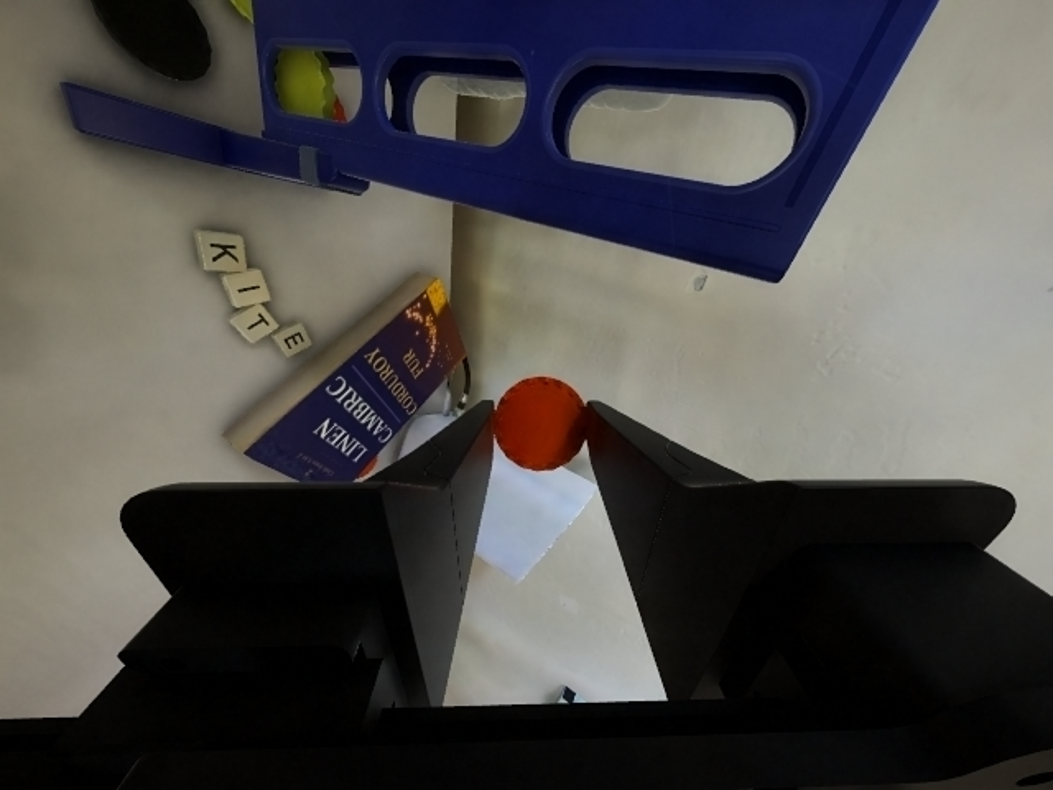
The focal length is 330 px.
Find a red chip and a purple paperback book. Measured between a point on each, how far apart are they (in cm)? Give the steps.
Red chip: at (542, 427), depth ~ 11.0 cm
Purple paperback book: at (354, 413), depth ~ 26.4 cm
Difference in the image plane ~ 14.5 cm
Depth difference = 26.4 - 11.0 = 15.4 cm
Distance = sqrt(difference in the image plane**2 + depth difference**2) = sqrt(14.5**2 + 15.4**2) = 21.2 cm
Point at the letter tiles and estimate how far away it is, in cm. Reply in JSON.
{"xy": [231, 255], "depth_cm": 17.7}
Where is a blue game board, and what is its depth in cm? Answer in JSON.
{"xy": [601, 41], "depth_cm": 7.3}
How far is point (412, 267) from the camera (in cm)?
29.0
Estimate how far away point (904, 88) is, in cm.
18.7
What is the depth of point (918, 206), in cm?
20.0
